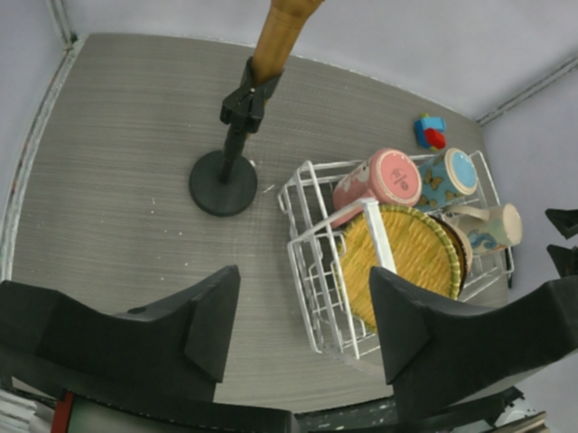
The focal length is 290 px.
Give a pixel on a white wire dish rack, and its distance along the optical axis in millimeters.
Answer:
[332, 246], 325 millimeters

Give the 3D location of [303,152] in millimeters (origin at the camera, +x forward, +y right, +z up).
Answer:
(514, 27, 117)

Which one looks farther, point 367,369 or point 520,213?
point 520,213

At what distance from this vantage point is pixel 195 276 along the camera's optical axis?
404 mm

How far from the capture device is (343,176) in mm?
459

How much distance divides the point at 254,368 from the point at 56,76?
723 millimetres

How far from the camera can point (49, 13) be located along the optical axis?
34.7 centimetres

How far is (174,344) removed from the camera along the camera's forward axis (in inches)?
3.05

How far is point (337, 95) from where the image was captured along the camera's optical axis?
22.77 inches

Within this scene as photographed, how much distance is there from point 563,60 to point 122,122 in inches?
41.98

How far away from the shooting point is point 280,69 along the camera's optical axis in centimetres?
26.1

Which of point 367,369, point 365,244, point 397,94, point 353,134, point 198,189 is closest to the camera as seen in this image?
point 367,369

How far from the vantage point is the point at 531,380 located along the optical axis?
510 mm

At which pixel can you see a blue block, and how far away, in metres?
[427,124], 0.596 metres

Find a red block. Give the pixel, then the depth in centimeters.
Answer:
[439, 141], 59.0 centimeters

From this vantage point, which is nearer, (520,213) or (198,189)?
(198,189)

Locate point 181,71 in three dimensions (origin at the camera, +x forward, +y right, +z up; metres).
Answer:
(0.479, -0.206, 0.277)

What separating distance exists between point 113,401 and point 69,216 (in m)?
0.465

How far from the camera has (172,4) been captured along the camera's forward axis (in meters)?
0.442

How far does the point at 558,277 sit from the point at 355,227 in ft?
2.103
